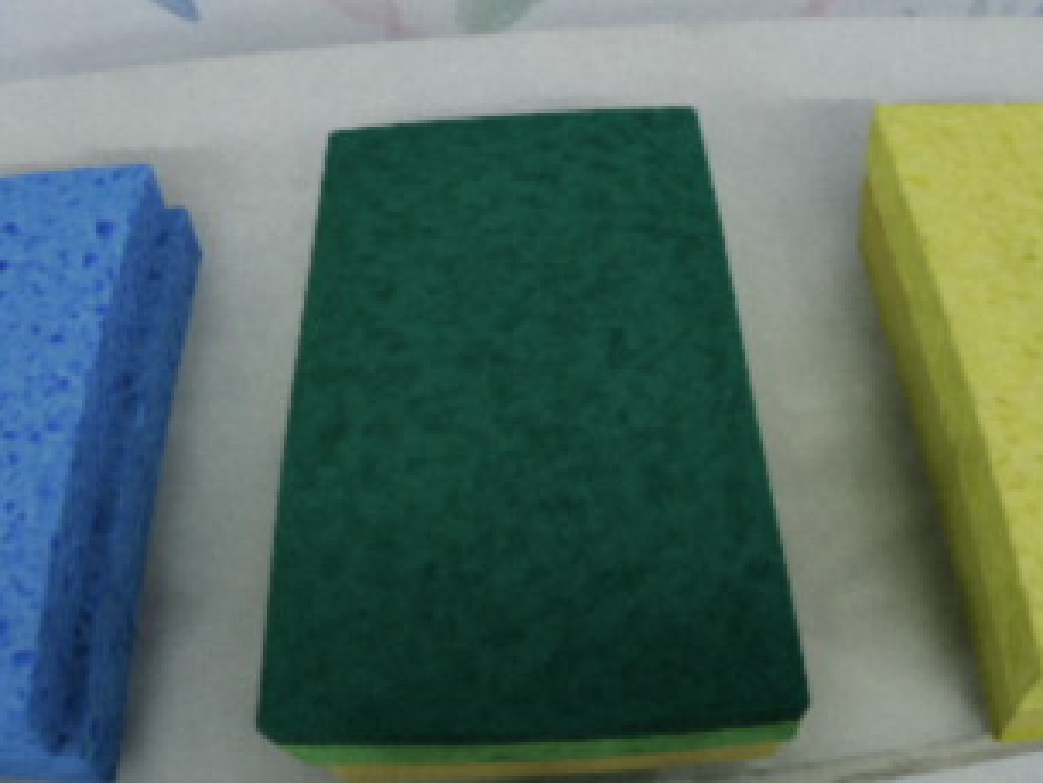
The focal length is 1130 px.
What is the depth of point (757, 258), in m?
0.237
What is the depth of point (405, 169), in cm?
19.7
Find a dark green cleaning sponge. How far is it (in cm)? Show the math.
Location: (500, 504)
Opposite edges: (284, 452), (758, 422)
Size in pixels = sqrt((758 - 284)^2 + (452 - 422)^2) = 475 px
Actual size: about 6.8 cm
Depth = focal length * actual size / size in pixels = 1130 * 6.8 / 475 = 16.2 cm
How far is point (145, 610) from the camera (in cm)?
17.9
